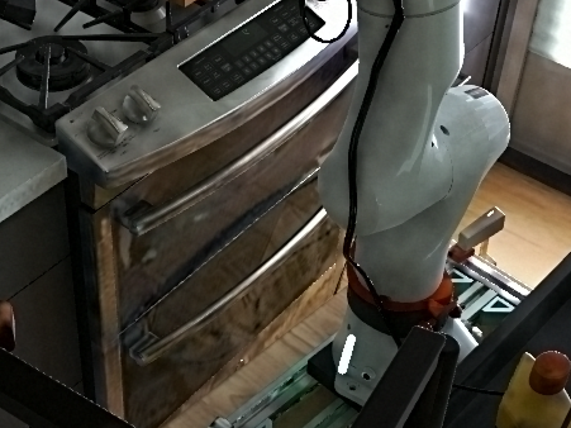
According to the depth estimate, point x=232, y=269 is seven feet from the camera.
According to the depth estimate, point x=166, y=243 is six feet from the camera.
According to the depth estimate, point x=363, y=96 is four feet from the camera.
